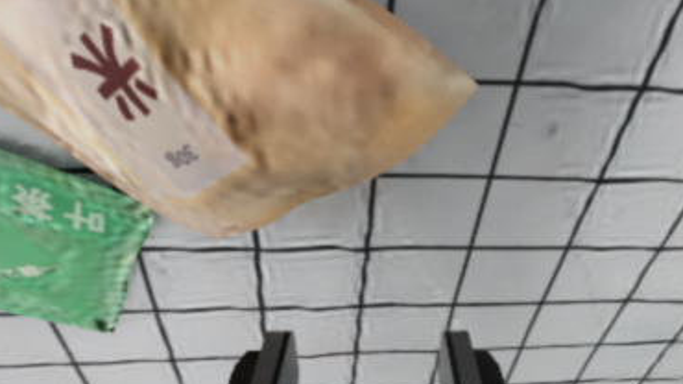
**Question:** what depth is point (x=168, y=198) at
Round it.
**Answer:** 0.14m.

**Question:** From point (x=294, y=124), how far is point (x=168, y=198)? Round it.
**Answer:** 0.05m.

**Question:** Give me the depth of point (x=309, y=180). Round it.
**Answer:** 0.13m.

**Question:** From where this photo was taken, how far away is point (x=357, y=39)? Round it.
**Answer:** 0.10m.

**Question:** Quick one: depth of point (x=179, y=130)? Round it.
**Answer:** 0.12m.

**Question:** For this image, determine the depth of point (x=72, y=45). Round it.
**Answer:** 0.11m.

**Question:** Where along the depth axis is point (x=462, y=82), counting from the camera? Round it.
**Answer:** 0.10m.

